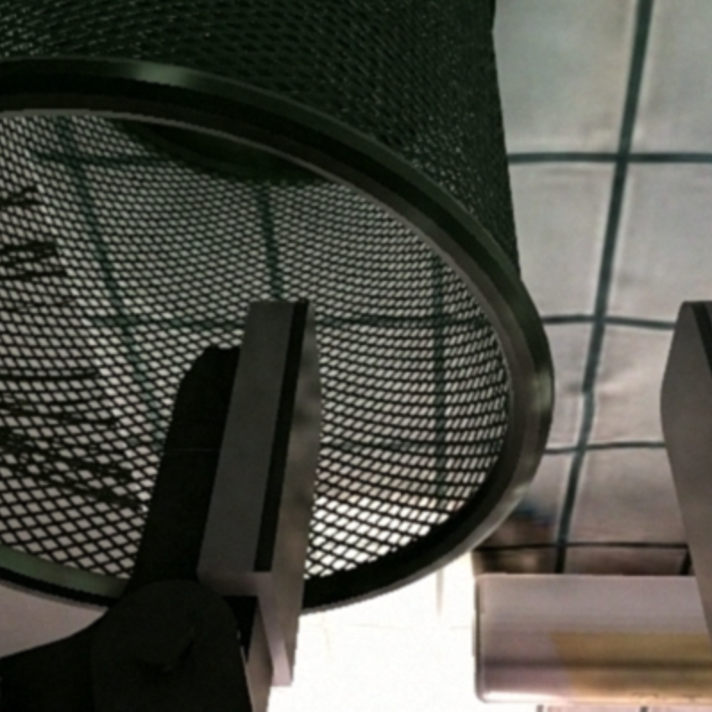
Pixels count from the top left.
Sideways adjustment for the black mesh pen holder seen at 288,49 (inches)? Left 1.3 inches
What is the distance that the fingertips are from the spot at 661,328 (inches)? 5.2 inches
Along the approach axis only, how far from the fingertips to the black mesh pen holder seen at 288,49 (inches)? 3.6 inches
